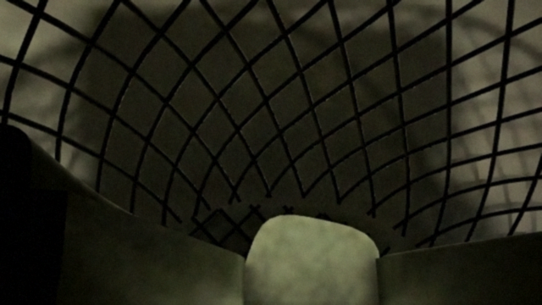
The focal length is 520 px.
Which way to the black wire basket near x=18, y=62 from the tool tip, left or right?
Left.
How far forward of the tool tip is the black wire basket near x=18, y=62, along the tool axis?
7 mm.
